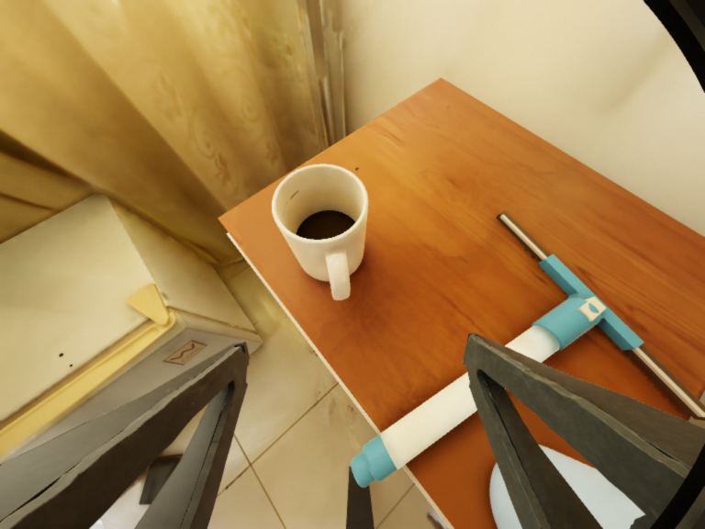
The depth of the white coffee mug is 25.5 cm.
The physical length of the white coffee mug comes to roughly 11.5 cm.
The width across the white coffee mug works out to 7.8 cm.
